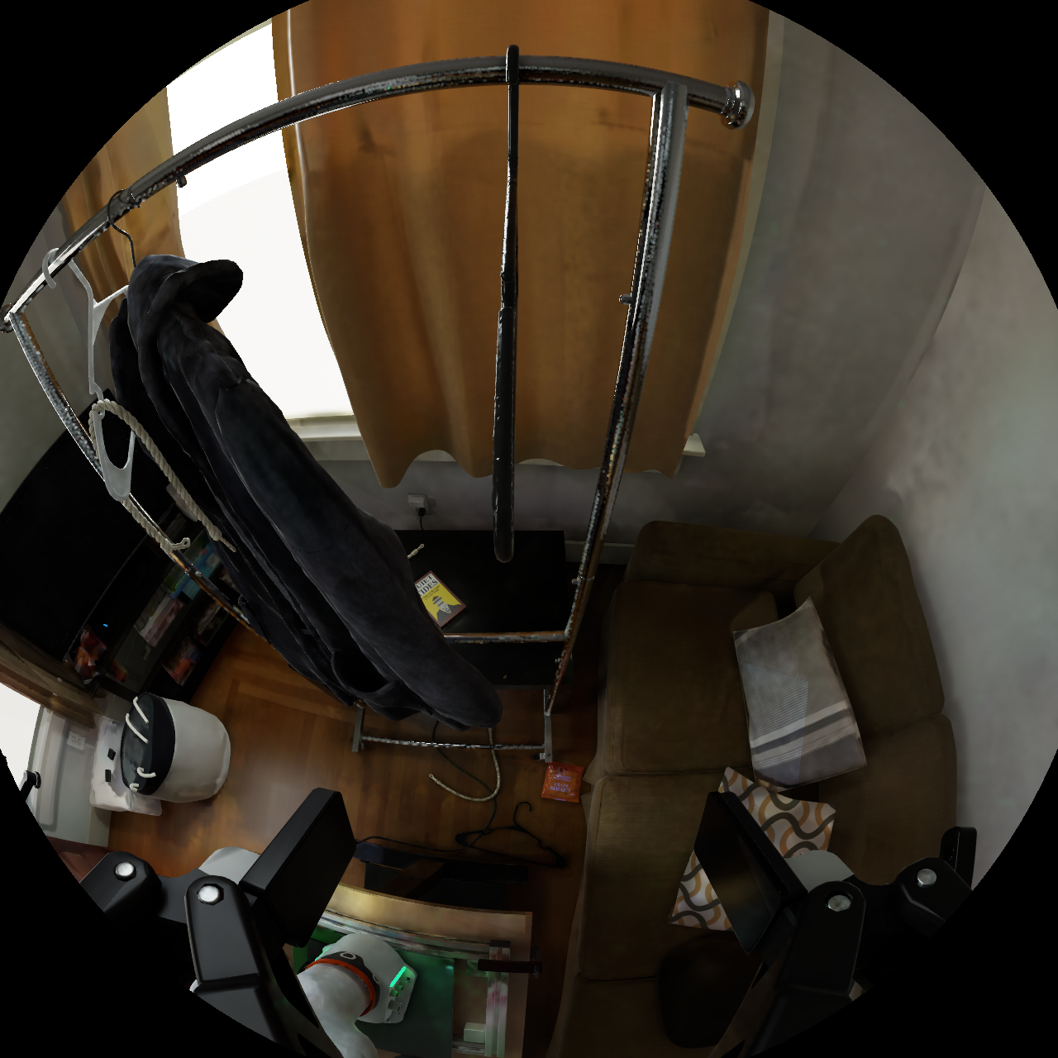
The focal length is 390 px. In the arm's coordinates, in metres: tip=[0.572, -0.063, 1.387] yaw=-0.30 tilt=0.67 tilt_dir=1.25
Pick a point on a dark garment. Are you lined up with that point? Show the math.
Dark garment: pixel (278, 538)
Spot straight below the gripper: (522, 790)
Gap right in the picture ≈ -0.225 m
Gap up in the picture ≈ 0.187 m
Picture right, in the arm's axes = (cos(yaw), sin(yaw)) = (cos(-0.30), sin(-0.30)) = (0.955, -0.296)
Picture up, in the arm's axes = (-sin(yaw), cos(yaw)) = (0.296, 0.955)
Move = gap right × picture right + gap up × picture up = -0.225 × (0.955, -0.296) + 0.187 × (0.296, 0.955) = (-0.160, 0.245) m
Target = tip + move = (0.572, -0.063) + (-0.160, 0.245) = (0.412, 0.182) m
Length of the move = √((-0.160)² + 0.245²) = 0.293 m
Lined up (within 0.02 m)? 0.293 ≥ 0.02, so no
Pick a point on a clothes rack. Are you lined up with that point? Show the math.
Clothes rack: pixel (661, 180)
Spot straight below the gripper: (522, 790)
Gap right in the picture ≈ 0.081 m
Gap up in the picture ≈ 0.278 m
Picture right, in the arm's axes = (cos(yaw), sin(yaw)) = (cos(-0.30), sin(-0.30)) = (0.955, -0.296)
Picture up, in the arm's axes = (-sin(yaw), cos(yaw)) = (0.296, 0.955)
Move = gap right × picture right + gap up × picture up = 0.081 × (0.955, -0.296) + 0.278 × (0.296, 0.955) = (0.160, 0.242) m
Target = tip + move = (0.572, -0.063) + (0.160, 0.242) = (0.732, 0.179) m
Length of the move = √(0.160² + 0.242²) = 0.290 m
Lined up (within 0.02 m)? 0.290 ≥ 0.02, so no
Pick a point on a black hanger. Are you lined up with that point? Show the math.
Black hanger: pixel (500, 477)
Spot straight below the gripper: (522, 790)
Gap right in the picture ≈ -0.009 m
Gap up in the picture ≈ 0.099 m
Picture right, in the arm's axes = (cos(yaw), sin(yaw)) = (cos(-0.30), sin(-0.30)) = (0.955, -0.296)
Picture up, in the arm's axes = (-sin(yaw), cos(yaw)) = (0.296, 0.955)
Move = gap right × picture right + gap up × picture up = -0.009 × (0.955, -0.296) + 0.099 × (0.296, 0.955) = (0.021, 0.097) m
Target = tip + move = (0.572, -0.063) + (0.021, 0.097) = (0.593, 0.034) m
Length of the move = √(0.021² + 0.097²) = 0.099 m
Lined up (within 0.02 m)? 0.099 ≥ 0.02, so no
